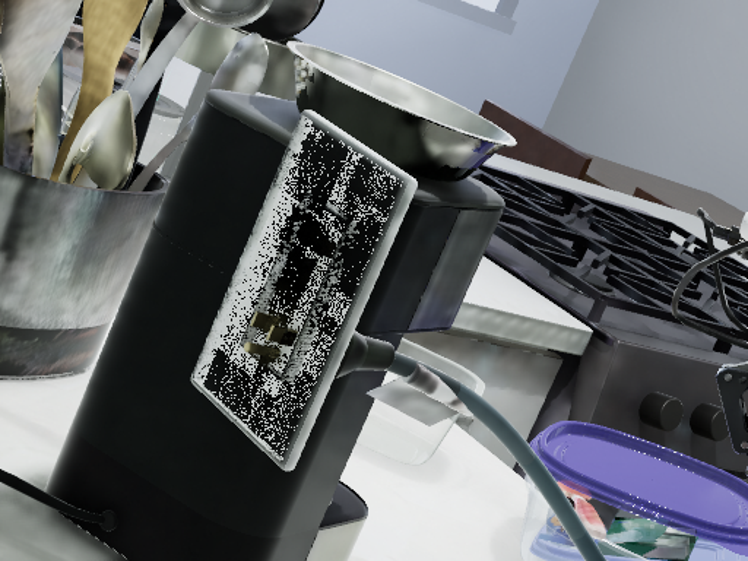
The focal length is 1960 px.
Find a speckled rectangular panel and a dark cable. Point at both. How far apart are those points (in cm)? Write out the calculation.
Speckled rectangular panel: pixel (300, 241), depth ≈ 74.9 cm
Dark cable: pixel (428, 402), depth ≈ 82.1 cm
Gap across the image ≈ 8.3 cm
Depth gap = 82.1 - 74.9 = 7.2 cm
Total distance = √(gap across the image² + depth gap²) = √(8.3² + 7.2²) = 11.0 cm
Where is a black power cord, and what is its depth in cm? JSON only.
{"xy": [31, 493], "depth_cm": 107.2}
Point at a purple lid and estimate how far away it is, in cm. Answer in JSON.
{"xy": [715, 491], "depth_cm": 138.3}
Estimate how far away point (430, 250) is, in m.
1.05
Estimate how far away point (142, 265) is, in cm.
106.2
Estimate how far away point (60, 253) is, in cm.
124.0
